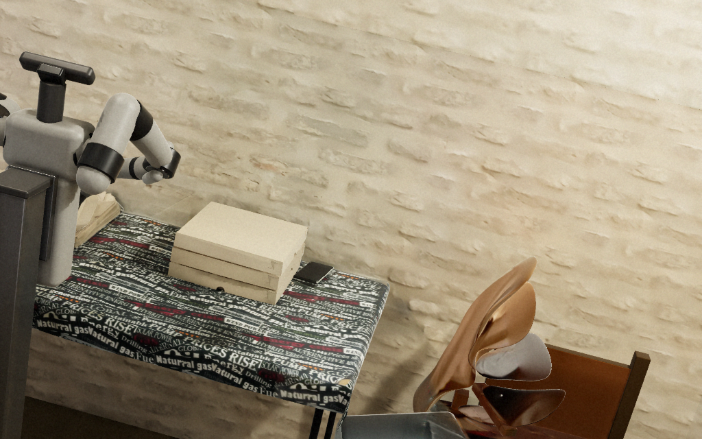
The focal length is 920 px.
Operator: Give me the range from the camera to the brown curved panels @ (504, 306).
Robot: 274 cm
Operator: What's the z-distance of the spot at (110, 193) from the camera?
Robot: 318 cm
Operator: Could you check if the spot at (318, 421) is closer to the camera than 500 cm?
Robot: yes
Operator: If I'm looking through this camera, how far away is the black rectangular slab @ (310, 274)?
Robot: 299 cm
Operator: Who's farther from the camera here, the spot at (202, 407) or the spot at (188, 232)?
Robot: the spot at (202, 407)
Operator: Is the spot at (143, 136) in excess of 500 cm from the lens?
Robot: no
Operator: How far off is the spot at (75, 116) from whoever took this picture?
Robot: 312 cm
